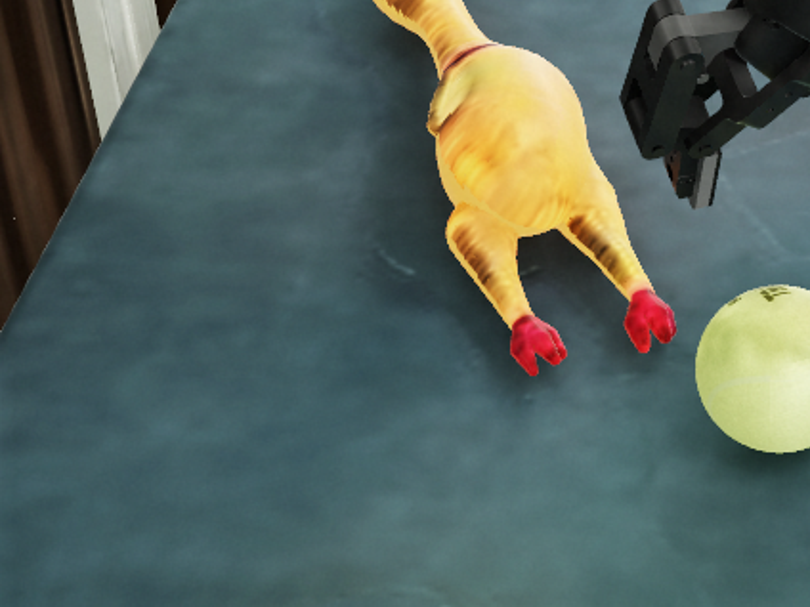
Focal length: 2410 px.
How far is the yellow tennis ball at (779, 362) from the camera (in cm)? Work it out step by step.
True span ≈ 6.5 cm
Opposite edges: (779, 286), (779, 452)
Span in the image = 452 - 286 = 166 px
Distance = focal length · true span / span in the image = 2410 · 6.5 / 166 = 94.4 cm
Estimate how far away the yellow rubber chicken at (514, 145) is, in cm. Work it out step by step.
True span ≈ 7.0 cm
Opposite edges: (441, 178), (582, 115)
Span in the image = √((582 - 441)² + (178 - 115)²) = 154 px
Distance = focal length · true span / span in the image = 2410 · 7.0 / 154 = 109.5 cm
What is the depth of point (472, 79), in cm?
108.3
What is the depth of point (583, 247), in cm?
105.8
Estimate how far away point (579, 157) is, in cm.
106.6
